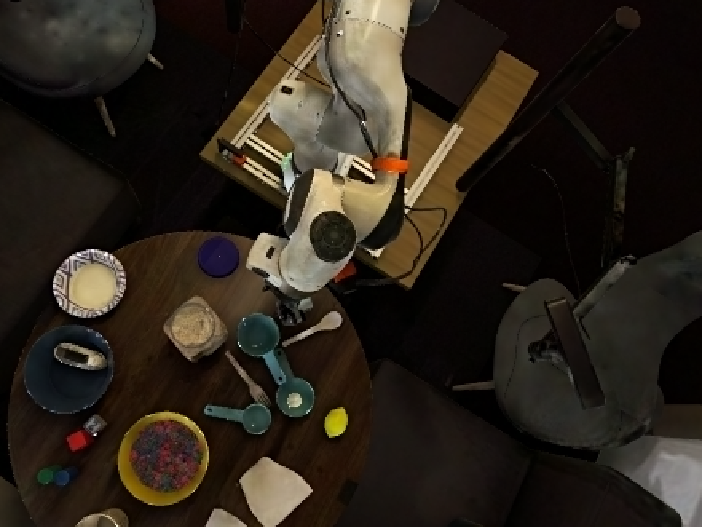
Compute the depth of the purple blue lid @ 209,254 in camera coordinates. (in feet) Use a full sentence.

The estimated depth of the purple blue lid @ 209,254 from the camera is 3.8 ft.

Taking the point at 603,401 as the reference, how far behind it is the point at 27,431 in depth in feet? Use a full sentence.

The offset in depth of the point at 27,431 relative to the point at 603,401 is 0.6 ft.

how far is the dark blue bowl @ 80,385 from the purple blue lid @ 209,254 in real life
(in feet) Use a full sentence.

The distance separating the purple blue lid @ 209,254 and the dark blue bowl @ 80,385 is roughly 1.3 ft.

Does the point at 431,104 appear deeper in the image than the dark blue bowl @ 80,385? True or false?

true

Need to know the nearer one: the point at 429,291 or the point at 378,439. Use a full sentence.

The nearer to the camera, of the point at 429,291 and the point at 378,439, is the point at 378,439.

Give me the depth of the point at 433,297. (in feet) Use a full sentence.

The distance between the camera and the point at 433,297 comes out to 7.9 ft.

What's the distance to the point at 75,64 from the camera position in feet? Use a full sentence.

The distance from the camera to the point at 75,64 is 6.3 ft.

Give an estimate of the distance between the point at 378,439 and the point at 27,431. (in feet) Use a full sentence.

The straight-line distance between the point at 378,439 and the point at 27,431 is 3.8 ft.

